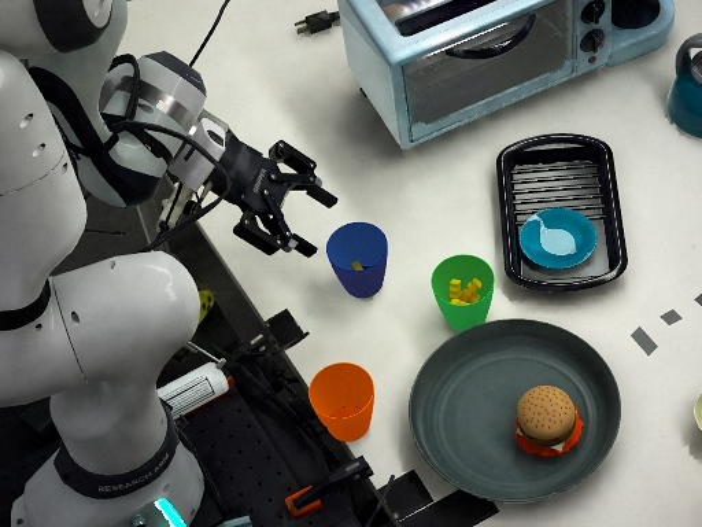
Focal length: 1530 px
### Depth estimate for pixel <499, 236>, please. [m]
About 2.0 metres.

### Depth estimate for pixel <98, 179>, please. [m]
About 1.7 metres.

### Depth estimate for the blue cup at pixel <370, 280>, please. [m]
About 1.9 metres.

### Depth estimate for the plate at pixel <483, 383>, please. [m]
About 1.9 metres.

### Depth estimate for the orange cup at pixel <343, 401>, please. [m]
About 1.9 metres.

### Depth estimate for pixel <409, 513>, please. [m]
About 1.8 metres.

### Depth of the black baking tray at pixel <528, 161> from the viewer? [m]
About 2.1 metres.

### Determine whether the toy hamburger at pixel <545, 423> is positioned at a distance of less than 0.79 metres from the camera.
Nope.

